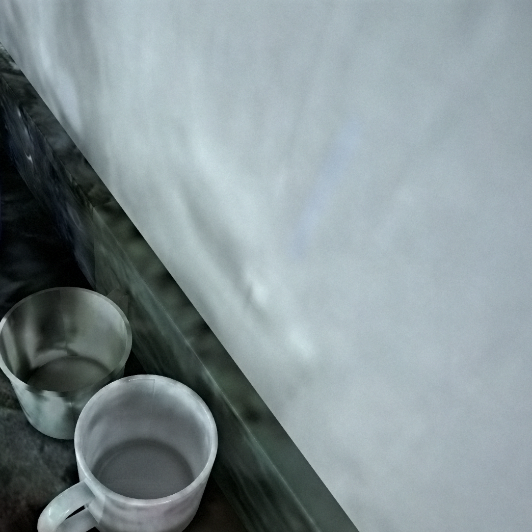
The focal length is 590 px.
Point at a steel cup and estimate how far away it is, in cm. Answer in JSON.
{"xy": [93, 342], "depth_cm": 44.8}
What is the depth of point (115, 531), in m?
0.357
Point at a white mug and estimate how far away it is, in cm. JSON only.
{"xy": [158, 435], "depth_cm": 41.5}
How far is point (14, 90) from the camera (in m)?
0.499
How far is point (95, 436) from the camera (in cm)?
37.7
